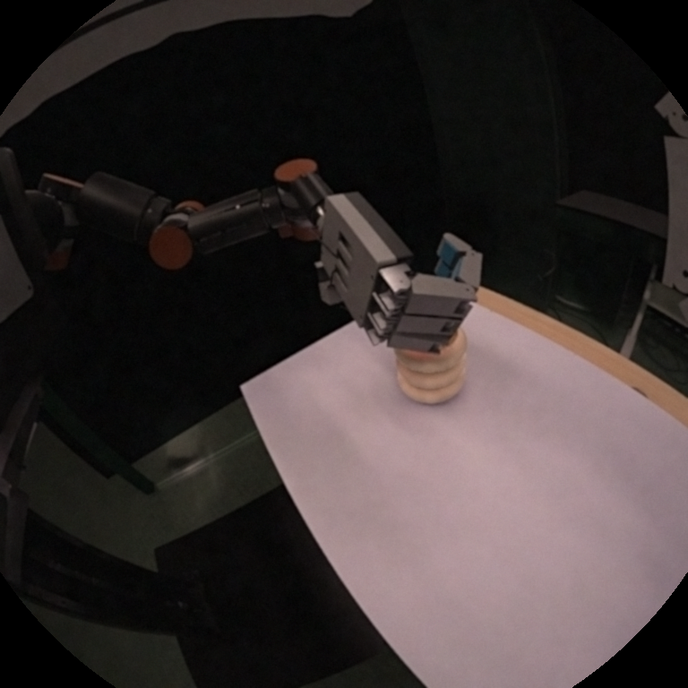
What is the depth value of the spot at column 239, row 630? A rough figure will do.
38 cm
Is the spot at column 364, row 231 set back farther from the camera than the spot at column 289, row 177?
No
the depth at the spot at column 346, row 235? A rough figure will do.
26 cm
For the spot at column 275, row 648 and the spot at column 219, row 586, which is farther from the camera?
The spot at column 219, row 586
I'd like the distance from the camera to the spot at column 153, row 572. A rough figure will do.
35 cm
